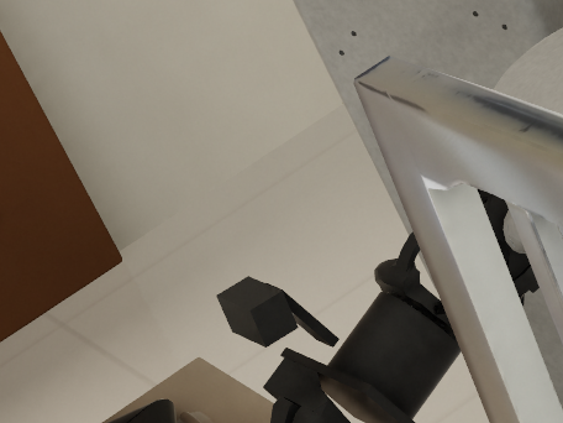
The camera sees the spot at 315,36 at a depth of 2.33 m.
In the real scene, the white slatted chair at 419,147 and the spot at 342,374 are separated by 0.18 m, point to point.
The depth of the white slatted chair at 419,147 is 1.79 m.
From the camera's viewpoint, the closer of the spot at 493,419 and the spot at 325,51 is the spot at 493,419.
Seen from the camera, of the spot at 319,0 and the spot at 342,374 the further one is the spot at 319,0.
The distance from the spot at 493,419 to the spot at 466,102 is 0.24 m.
